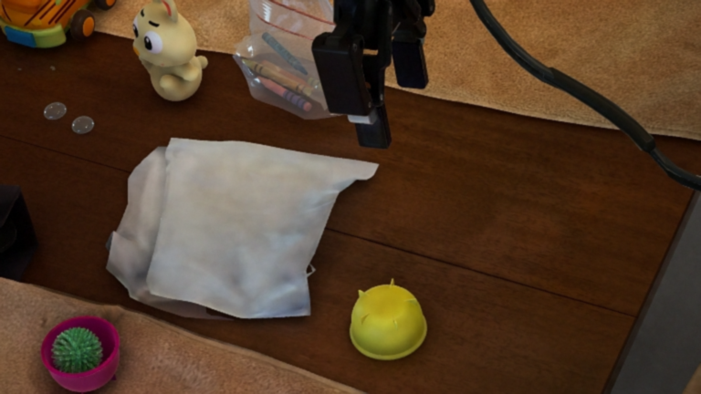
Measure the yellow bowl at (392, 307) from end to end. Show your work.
Actual size ≈ 6.0 cm
Opposite edges: (350, 334), (421, 309)
Apparent size = sqrt((421 - 350)^2 + (334 - 309)^2) = 75 px
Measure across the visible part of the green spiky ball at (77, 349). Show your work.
Actual size ≈ 3.7 cm
Opposite edges: (52, 355), (99, 345)
Apparent size = sqrt((99 - 52)^2 + (355 - 345)^2) = 48 px
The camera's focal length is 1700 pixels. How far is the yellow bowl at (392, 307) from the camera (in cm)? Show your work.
Distance = focal length * actual size / apparent size = 1700 * 6.0 / 75 = 136.0 cm
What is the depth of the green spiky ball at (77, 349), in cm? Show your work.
Distance = focal length * actual size / apparent size = 1700 * 3.7 / 48 = 131.0 cm
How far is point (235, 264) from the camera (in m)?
1.371
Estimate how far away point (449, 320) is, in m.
1.325
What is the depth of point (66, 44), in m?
1.605
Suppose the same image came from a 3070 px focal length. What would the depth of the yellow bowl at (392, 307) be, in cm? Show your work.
Distance = focal length * actual size / apparent size = 3070 * 6.0 / 75 = 245.6 cm
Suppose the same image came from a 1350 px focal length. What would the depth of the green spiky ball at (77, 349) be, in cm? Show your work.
Distance = focal length * actual size / apparent size = 1350 * 3.7 / 48 = 104.1 cm
